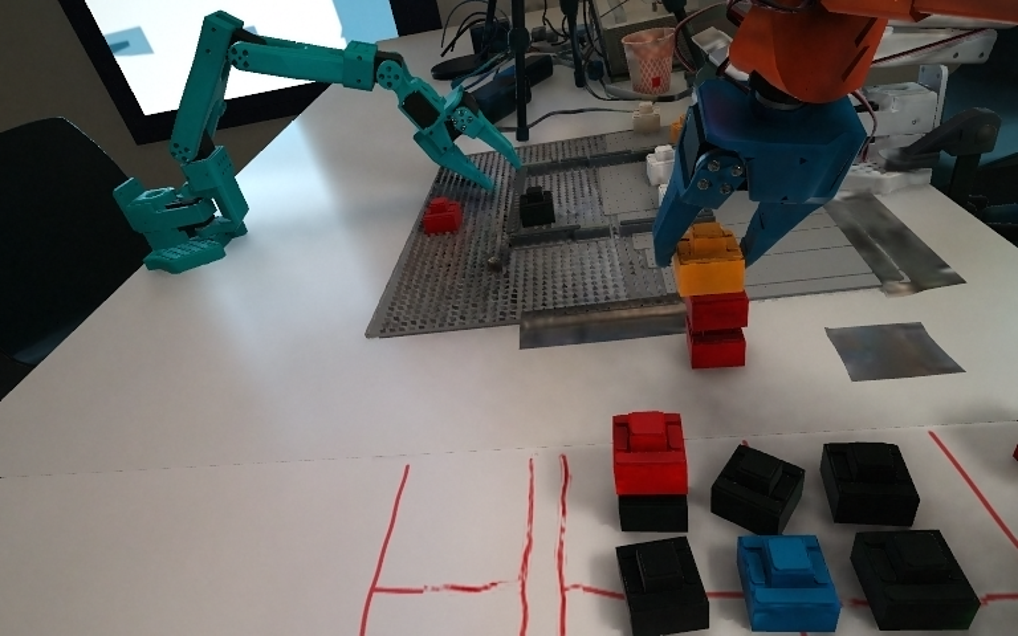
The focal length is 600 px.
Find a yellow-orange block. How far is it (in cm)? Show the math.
Pixel: (717, 268)
Opposite edges: (705, 222), (711, 294)
Span in pixels = √((711 − 705)² + (294 − 222)²) = 72 px
True span ≈ 3.8 cm
Distance = focal length × true span ÷ span in pixels = 600 × 3.8 ÷ 72 = 31.7 cm
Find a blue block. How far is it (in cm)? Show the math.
Pixel: (782, 583)
Opposite edges: (789, 535), (789, 632)
Span in pixels = 632 − 535 = 97 px
True span ≈ 3.9 cm
Distance = focal length × true span ÷ span in pixels = 600 × 3.9 ÷ 97 = 24.1 cm
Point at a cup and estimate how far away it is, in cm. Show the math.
Pixel: (656, 64)
Opposite edges: (627, 61), (672, 61)
Span in pixels = 672 − 627 = 45 px
True span ≈ 6.1 cm
Distance = focal length × true span ÷ span in pixels = 600 × 6.1 ÷ 45 = 81.3 cm
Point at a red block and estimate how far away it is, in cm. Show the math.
Pixel: (635, 464)
Opposite edges: (650, 410), (650, 494)
Span in pixels = 494 − 410 = 84 px
True span ≈ 3.8 cm
Distance = focal length × true span ÷ span in pixels = 600 × 3.8 ÷ 84 = 27.1 cm
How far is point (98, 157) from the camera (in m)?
1.303
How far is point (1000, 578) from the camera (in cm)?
24.8
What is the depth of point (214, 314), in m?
0.560
